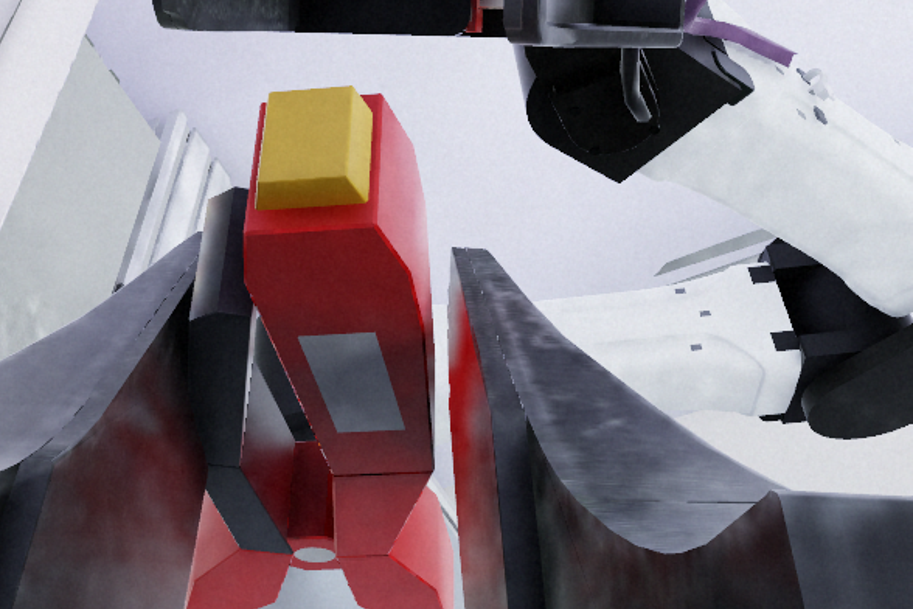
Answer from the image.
Question: Does the point at (749, 156) lie left or right of the jaws?
Answer: right

Question: Is the point at (749, 156) still farther away than 0.4 m along the line the tool tip is pointing? Reply YES or NO.
Answer: NO

